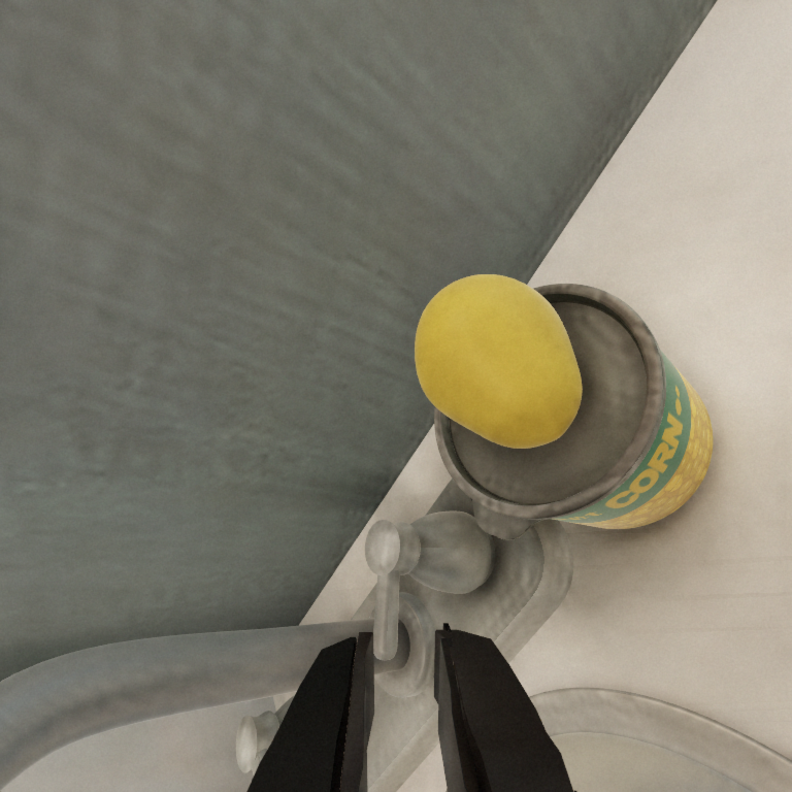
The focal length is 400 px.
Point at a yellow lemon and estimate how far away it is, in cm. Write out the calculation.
Pixel: (490, 367)
Opposite edges: (421, 313), (580, 404)
Size in pixels = √((580 - 421)² + (404 - 313)²) = 183 px
Real size ≈ 3.9 cm
Distance from the camera = focal length × real size / size in pixels = 400 × 3.9 / 183 = 8.5 cm
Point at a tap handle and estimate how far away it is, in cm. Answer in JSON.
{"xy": [429, 559], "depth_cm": 13.2}
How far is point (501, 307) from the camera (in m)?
0.081
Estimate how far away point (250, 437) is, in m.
0.166
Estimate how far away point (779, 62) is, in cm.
13.9
